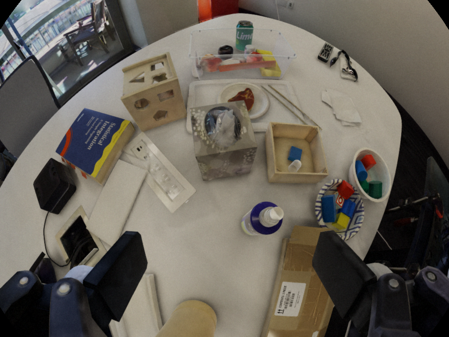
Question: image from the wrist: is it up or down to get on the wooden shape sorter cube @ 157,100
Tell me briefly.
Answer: Up, as the camera sees it.

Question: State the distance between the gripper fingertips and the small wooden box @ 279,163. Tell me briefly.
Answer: The gap is 37.5cm.

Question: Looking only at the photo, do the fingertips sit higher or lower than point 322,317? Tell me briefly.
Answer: The fingertips are higher in the photo.

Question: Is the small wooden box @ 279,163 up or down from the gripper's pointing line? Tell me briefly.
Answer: The gripper should go down.

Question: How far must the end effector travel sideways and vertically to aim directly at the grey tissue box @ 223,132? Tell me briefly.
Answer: It needs 0.4cm left and 4.9cm up.

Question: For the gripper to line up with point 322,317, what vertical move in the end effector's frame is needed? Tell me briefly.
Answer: It's 30.1cm down.

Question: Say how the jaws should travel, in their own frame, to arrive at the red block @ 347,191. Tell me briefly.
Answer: It's 28.3cm right, 7.4cm down and 25.7cm forward in the gripper's frame.

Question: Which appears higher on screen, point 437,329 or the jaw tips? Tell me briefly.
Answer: In the image, the jaw tips appear higher than point 437,329.

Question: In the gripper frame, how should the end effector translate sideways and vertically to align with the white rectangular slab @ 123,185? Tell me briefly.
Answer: It's 25.4cm left and 7.5cm down.

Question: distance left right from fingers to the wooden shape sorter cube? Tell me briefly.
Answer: 16.3cm left.

